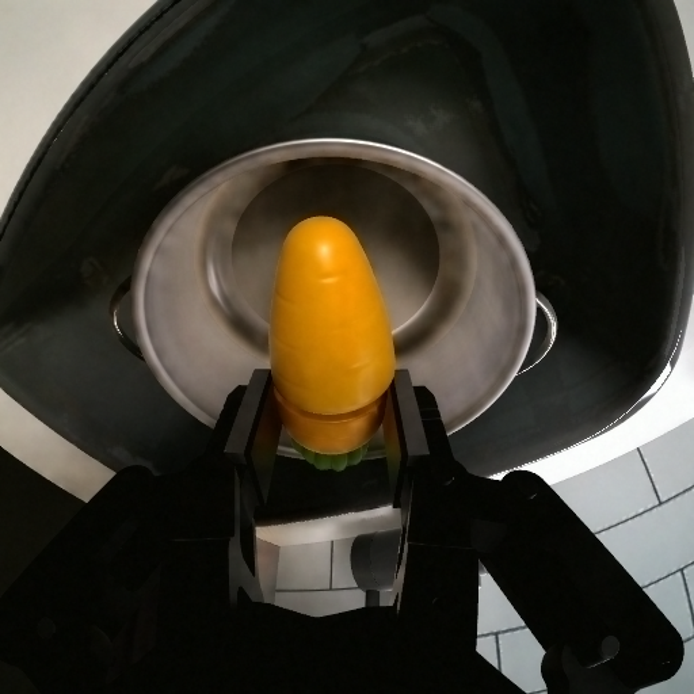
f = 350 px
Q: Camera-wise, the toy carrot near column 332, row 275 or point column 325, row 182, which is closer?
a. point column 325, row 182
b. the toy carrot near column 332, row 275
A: b.
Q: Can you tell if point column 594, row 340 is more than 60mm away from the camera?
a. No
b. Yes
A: b.
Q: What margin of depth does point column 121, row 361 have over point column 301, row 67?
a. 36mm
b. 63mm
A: b.
